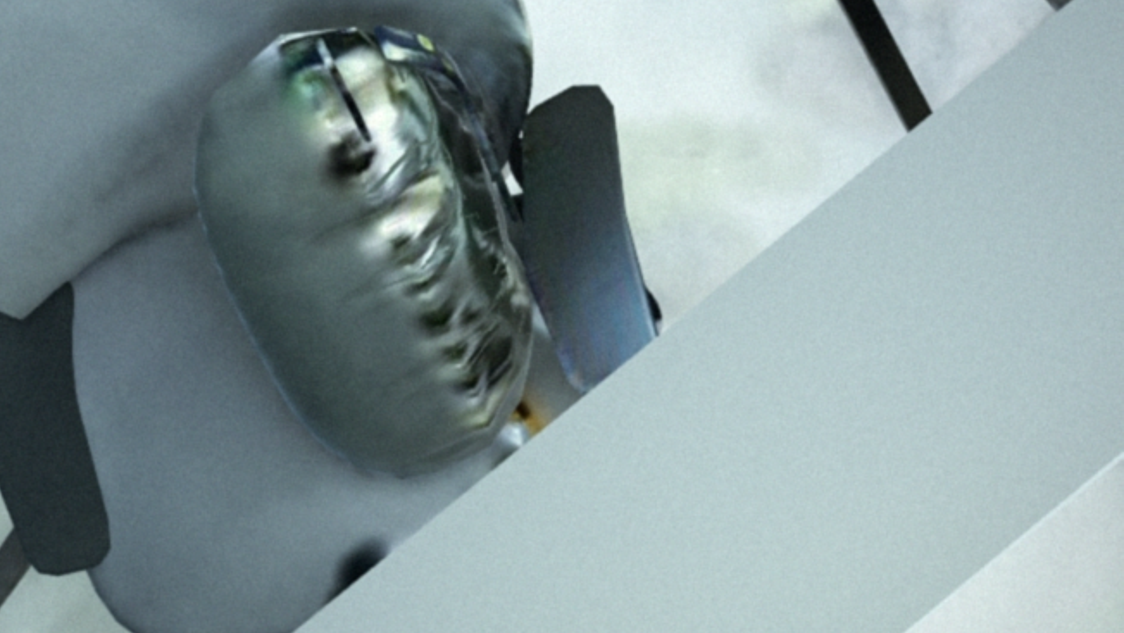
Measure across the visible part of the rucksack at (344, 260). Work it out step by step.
Actual span ≈ 27.3 cm
Edges: (234, 305), (510, 194)
Apparent span = √((510 - 234)² + (305 - 194)²) = 297 px
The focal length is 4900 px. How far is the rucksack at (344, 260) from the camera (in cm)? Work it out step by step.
Depth = focal length · actual span / apparent span = 4900 · 27.3 / 297 = 450.4 cm
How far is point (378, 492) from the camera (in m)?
4.51
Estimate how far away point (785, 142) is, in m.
5.03
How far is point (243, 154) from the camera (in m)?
4.18
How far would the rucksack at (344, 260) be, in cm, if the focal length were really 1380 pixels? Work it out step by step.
Depth = focal length · actual span / apparent span = 1380 · 27.3 / 297 = 126.8 cm
